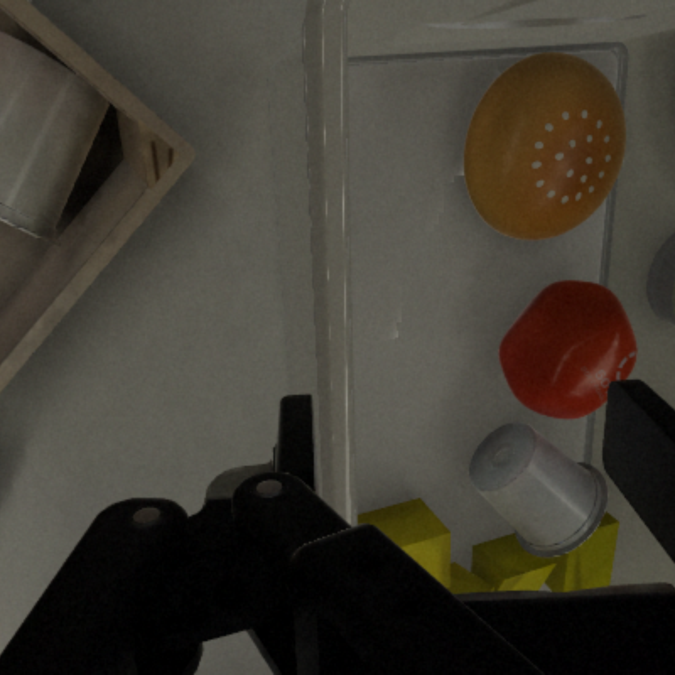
Please compute the straight-line distance between the coffee pod at (9,124) and the red toy at (583,323).
=> ~21.6 centimetres.
how wide the toy bun at (532,140) is?
=> ~6.5 centimetres.
I'm trying to tell which is farther from the camera, the red toy at (583,323) or the coffee pod at (9,124).
=> The red toy.
